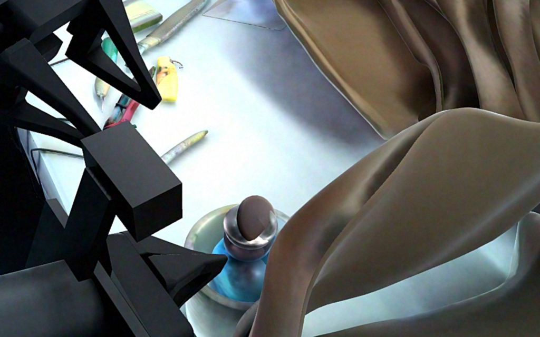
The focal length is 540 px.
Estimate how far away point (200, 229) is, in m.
0.395
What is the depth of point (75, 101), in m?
0.312
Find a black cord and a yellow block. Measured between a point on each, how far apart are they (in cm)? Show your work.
Black cord: pixel (30, 182), depth ≈ 59.3 cm
Yellow block: pixel (167, 87), depth ≈ 60.2 cm
Difference across the image ≈ 18.3 cm
Depth difference = 60.2 - 59.3 = 0.9 cm
Distance = √(difference across the image² + depth difference²) = √(18.3² + 0.9²) = 18.3 cm
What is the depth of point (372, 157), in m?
0.250
